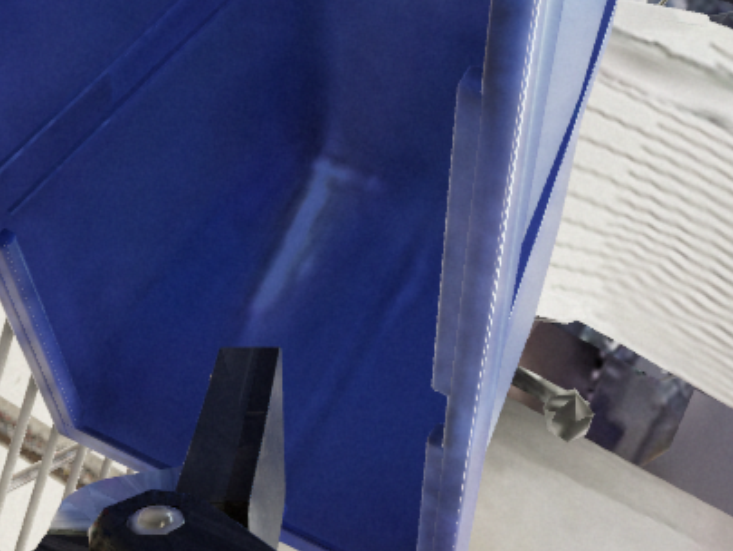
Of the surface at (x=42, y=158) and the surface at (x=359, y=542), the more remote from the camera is the surface at (x=359, y=542).
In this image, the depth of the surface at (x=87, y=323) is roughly 38.4 centimetres.
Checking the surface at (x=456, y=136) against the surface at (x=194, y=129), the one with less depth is the surface at (x=456, y=136).
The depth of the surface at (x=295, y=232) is 43.5 centimetres.
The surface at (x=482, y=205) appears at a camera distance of 21.2 centimetres.
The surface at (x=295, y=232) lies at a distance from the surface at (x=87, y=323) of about 8.3 centimetres.
